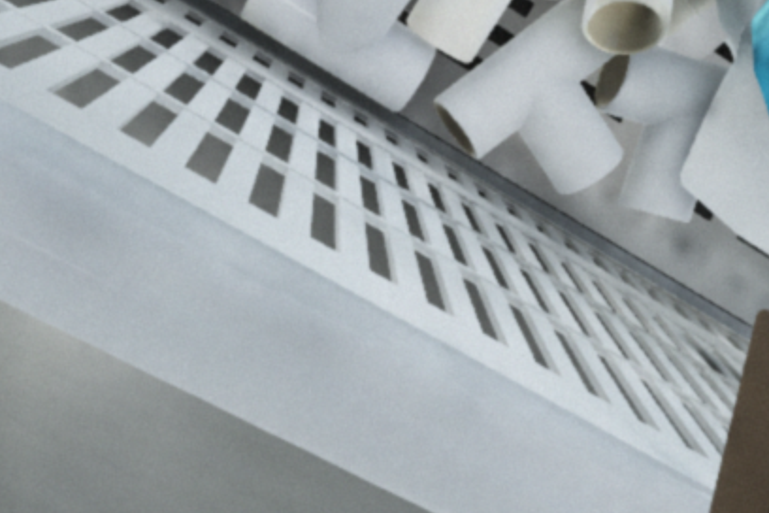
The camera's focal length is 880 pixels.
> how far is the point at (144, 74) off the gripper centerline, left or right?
16 millimetres to the left.
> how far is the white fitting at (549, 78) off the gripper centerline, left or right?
68 millimetres to the right.
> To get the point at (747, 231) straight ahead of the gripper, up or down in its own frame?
Down.
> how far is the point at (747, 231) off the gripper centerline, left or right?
115 millimetres to the right.
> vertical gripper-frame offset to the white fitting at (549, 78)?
13 millimetres up.
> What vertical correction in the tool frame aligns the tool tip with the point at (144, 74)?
20 millimetres up.
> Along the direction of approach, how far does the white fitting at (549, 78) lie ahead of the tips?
149 millimetres.
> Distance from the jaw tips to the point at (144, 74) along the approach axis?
79 millimetres.
